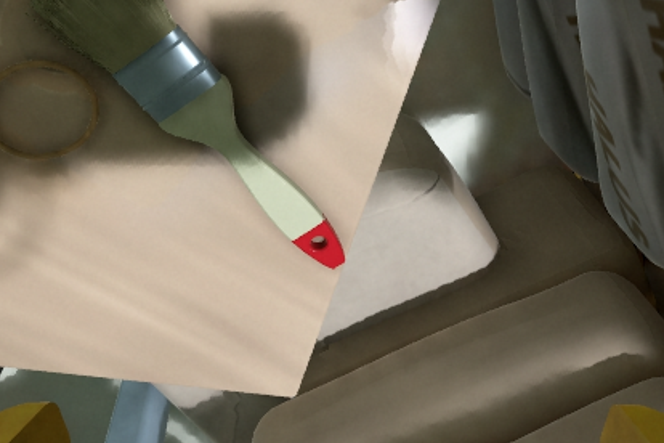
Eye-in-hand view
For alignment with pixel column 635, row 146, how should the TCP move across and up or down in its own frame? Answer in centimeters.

16 cm right / 7 cm down

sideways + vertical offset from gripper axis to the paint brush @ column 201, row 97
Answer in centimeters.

7 cm left / 2 cm down

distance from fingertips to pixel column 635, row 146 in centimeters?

27 cm

